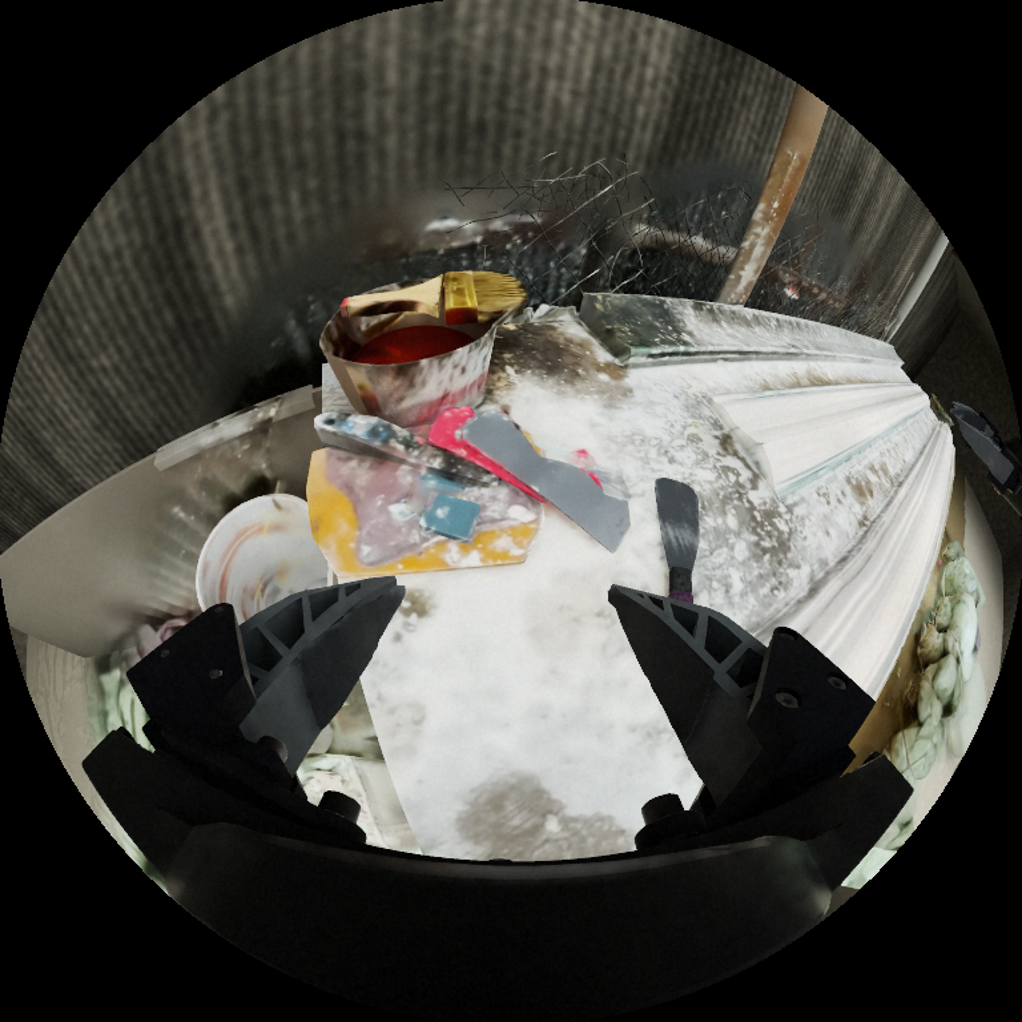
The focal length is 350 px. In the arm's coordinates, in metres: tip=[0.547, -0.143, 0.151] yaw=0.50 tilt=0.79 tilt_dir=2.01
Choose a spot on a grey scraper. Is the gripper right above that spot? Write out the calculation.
Grey scraper: pixel (554, 481)
Spot straight below the gripper: (492, 643)
Gap right in the image: about 0.042 m
Gap up in the image: about 0.125 m
Image right, in the arm's axes = (cos(yaw), sin(yaw)) = (cos(0.50), sin(0.50)) = (0.878, 0.479)
Image up, in the arm's axes = (-sin(yaw), cos(yaw)) = (-0.479, 0.878)
Move = gap right * image right + gap up * image up = 0.042 * (0.878, 0.479) + 0.125 * (-0.479, 0.878) = (-0.023, 0.130) m
Target = tip + move = (0.547, -0.143) + (-0.023, 0.130) = (0.524, -0.013) m
Distance to move = sqrt((-0.023)^2 + 0.130^2) = 0.132 m
Lined up (within 0.02 m)? 0.132 >= 0.02, so no
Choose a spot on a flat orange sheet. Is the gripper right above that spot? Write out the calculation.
Flat orange sheet: pixel (371, 499)
Spot straight below the gripper: (492, 643)
Gap right in the image: about -0.100 m
Gap up in the image: about 0.100 m
Image right, in the arm's axes = (cos(yaw), sin(yaw)) = (cos(0.50), sin(0.50)) = (0.878, 0.479)
Image up, in the arm's axes = (-sin(yaw), cos(yaw)) = (-0.479, 0.878)
Move = gap right * image right + gap up * image up = -0.100 * (0.878, 0.479) + 0.100 * (-0.479, 0.878) = (-0.136, 0.040) m
Target = tip + move = (0.547, -0.143) + (-0.136, 0.040) = (0.411, -0.103) m
Distance to move = sqrt((-0.136)^2 + 0.040^2) = 0.142 m
Lined up (within 0.02 m)? 0.142 >= 0.02, so no
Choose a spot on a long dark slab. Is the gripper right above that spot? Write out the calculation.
Long dark slab: pixel (648, 329)
Spot straight below the gripper: (492, 643)
Gap right in the image: about 0.187 m
Gap up in the image: about 0.393 m
Image right, in the arm's axes = (cos(yaw), sin(yaw)) = (cos(0.50), sin(0.50)) = (0.878, 0.479)
Image up, in the arm's axes = (-sin(yaw), cos(yaw)) = (-0.479, 0.878)
Move = gap right * image right + gap up * image up = 0.187 * (0.878, 0.479) + 0.393 * (-0.479, 0.878) = (-0.024, 0.435) m
Target = tip + move = (0.547, -0.143) + (-0.024, 0.435) = (0.523, 0.292) m
Distance to move = sqrt((-0.024)^2 + 0.435^2) = 0.436 m
Lined up (within 0.02 m)? 0.436 >= 0.02, so no
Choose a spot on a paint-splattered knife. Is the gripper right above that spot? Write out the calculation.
Paint-splattered knife: pixel (345, 435)
Spot straight below the gripper: (492, 643)
Gap right in the image: about -0.133 m
Gap up in the image: about 0.149 m
Image right, in the arm's axes = (cos(yaw), sin(yaw)) = (cos(0.50), sin(0.50)) = (0.878, 0.479)
Image up, in the arm's axes = (-sin(yaw), cos(yaw)) = (-0.479, 0.878)
Move = gap right * image right + gap up * image up = -0.133 * (0.878, 0.479) + 0.149 * (-0.479, 0.878) = (-0.188, 0.067) m
Target = tip + move = (0.547, -0.143) + (-0.188, 0.067) = (0.359, -0.076) m
Distance to move = sqrt((-0.188)^2 + 0.067^2) = 0.200 m
Lined up (within 0.02 m)? 0.200 >= 0.02, so no
